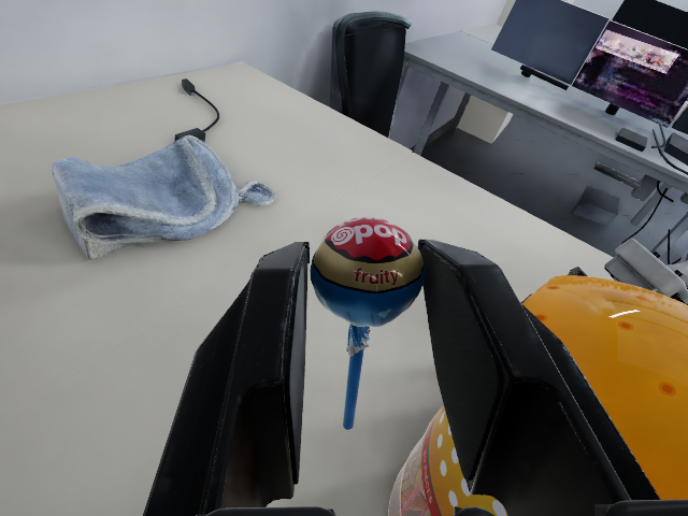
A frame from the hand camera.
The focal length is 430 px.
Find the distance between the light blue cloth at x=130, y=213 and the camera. It's roughly 39.5 centimetres from the lens.
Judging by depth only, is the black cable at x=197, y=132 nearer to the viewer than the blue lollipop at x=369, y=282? No
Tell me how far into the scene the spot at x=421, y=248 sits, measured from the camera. It's roughly 10.2 centimetres from the lens.
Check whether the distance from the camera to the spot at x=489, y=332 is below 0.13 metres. Yes
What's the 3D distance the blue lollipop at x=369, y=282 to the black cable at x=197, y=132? Close to 59.2 centimetres.
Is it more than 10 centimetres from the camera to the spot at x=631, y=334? Yes
